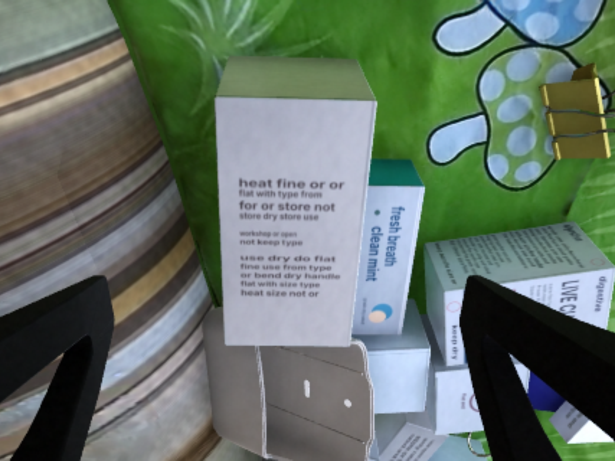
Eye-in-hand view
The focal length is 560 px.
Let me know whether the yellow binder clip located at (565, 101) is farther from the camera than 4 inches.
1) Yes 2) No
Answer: 1
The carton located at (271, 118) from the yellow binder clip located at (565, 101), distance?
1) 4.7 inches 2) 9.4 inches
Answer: 1
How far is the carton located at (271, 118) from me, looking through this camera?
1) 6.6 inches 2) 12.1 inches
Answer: 1
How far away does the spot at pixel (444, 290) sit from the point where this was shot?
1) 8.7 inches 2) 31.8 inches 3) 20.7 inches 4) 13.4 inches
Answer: 1
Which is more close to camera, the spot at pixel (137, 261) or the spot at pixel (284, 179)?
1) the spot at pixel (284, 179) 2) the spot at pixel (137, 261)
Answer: 1
